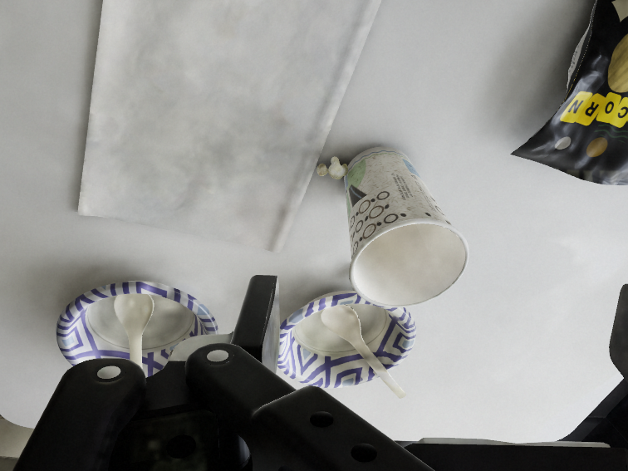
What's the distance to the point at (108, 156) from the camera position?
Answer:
19.2in
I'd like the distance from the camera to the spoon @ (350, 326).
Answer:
25.6in
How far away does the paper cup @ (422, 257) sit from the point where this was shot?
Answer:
19.7in
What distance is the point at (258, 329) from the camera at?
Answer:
5.0in
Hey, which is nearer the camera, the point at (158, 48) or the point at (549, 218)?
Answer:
the point at (158, 48)
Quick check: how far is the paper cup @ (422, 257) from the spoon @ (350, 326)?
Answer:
6.9in
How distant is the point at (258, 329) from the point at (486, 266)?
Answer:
21.2in
